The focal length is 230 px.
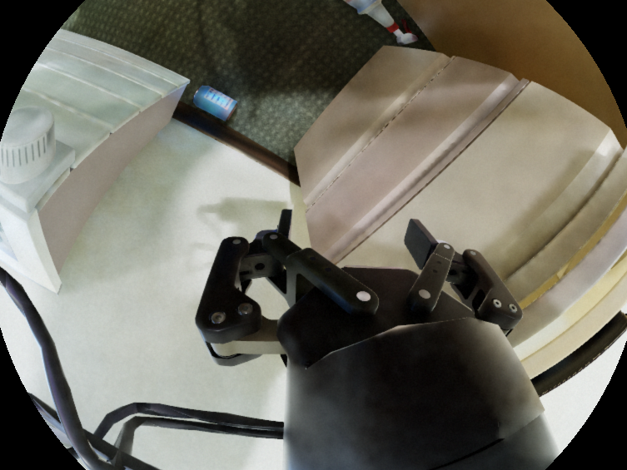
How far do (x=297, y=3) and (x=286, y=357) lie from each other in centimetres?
70.5

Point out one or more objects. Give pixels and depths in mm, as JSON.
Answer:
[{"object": "bottle", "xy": [366, 2], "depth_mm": 328}, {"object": "light beige wooden furniture", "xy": [545, 312], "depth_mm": 80}]

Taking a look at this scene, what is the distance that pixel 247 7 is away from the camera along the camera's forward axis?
351 millimetres

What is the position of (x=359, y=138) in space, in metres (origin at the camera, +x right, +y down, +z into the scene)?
(0.078, -0.166, 0.360)

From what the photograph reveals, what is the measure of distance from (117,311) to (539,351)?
0.404 metres

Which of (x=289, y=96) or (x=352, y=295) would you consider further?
(x=289, y=96)

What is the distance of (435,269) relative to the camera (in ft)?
0.298

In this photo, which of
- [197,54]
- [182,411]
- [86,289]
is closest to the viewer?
[182,411]

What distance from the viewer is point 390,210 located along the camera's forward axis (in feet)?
0.836

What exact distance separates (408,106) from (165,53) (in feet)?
2.116

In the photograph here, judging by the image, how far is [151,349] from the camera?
184 millimetres

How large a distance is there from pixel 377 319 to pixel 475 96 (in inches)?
11.17

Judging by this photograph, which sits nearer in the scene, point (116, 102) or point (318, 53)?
point (116, 102)

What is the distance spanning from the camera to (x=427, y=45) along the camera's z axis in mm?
459

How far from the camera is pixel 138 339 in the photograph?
180 millimetres

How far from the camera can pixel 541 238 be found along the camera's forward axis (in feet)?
0.377

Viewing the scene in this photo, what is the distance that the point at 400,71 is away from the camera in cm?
32.5

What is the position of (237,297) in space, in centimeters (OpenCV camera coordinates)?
(-2.7, 2.2, 7.6)
